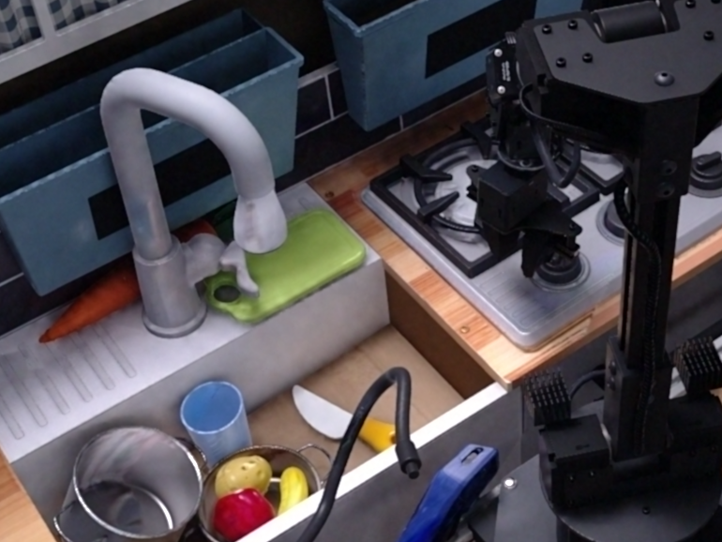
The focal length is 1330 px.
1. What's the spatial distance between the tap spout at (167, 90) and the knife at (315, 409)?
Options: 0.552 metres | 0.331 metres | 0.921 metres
0.331 metres
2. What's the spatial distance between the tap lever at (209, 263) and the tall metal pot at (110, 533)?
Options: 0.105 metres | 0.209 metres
0.209 metres
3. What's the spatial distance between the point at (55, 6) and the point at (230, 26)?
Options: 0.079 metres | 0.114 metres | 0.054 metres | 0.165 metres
0.165 metres
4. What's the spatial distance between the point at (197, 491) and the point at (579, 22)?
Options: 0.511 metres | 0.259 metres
0.511 metres
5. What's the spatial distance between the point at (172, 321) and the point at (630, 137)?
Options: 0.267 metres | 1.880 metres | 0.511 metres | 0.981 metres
0.511 metres
